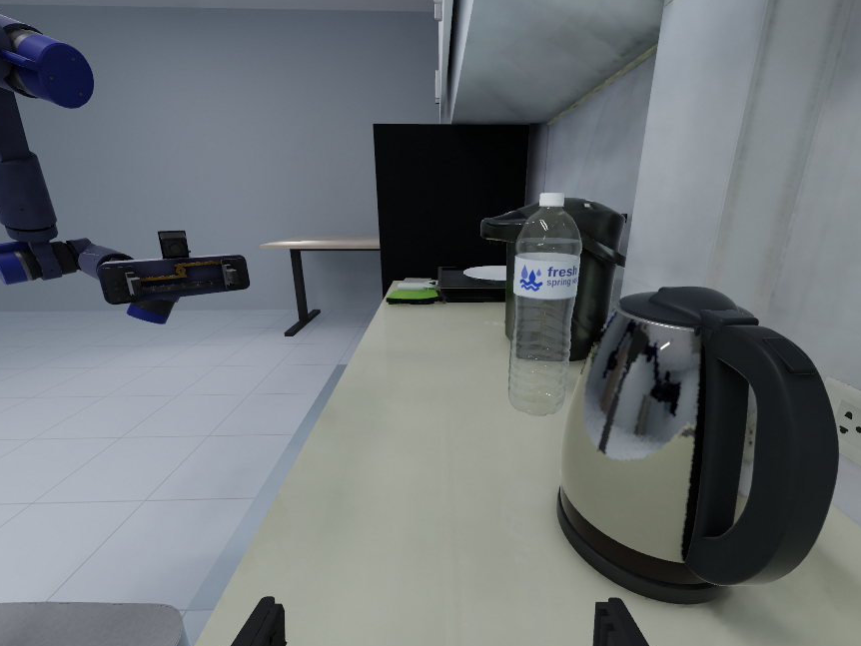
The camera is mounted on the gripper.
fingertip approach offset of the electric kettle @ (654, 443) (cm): 16.6
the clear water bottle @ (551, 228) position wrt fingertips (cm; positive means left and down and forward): -13.0, -14.6, +39.7
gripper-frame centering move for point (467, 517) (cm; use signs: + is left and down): -2.0, +15.6
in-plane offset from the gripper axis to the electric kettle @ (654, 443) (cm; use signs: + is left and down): -14.9, +3.0
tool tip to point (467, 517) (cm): 30.4
